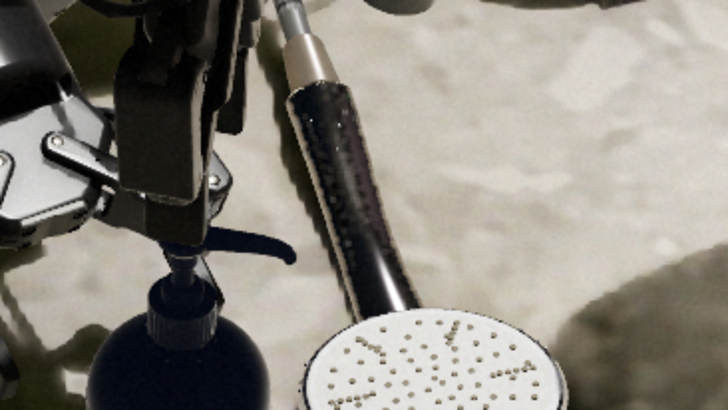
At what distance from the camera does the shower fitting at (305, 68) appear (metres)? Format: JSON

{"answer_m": 1.6}

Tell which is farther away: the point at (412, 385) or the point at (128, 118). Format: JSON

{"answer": "point at (412, 385)"}

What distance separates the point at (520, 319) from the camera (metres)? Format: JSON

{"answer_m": 1.5}

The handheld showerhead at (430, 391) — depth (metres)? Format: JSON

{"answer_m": 1.4}

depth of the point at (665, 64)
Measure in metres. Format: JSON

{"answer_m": 1.6}

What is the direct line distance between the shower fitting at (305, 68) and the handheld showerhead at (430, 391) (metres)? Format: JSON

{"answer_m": 0.2}

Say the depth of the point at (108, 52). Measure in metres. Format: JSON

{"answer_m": 1.6}

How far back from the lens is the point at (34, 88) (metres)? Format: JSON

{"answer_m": 1.4}

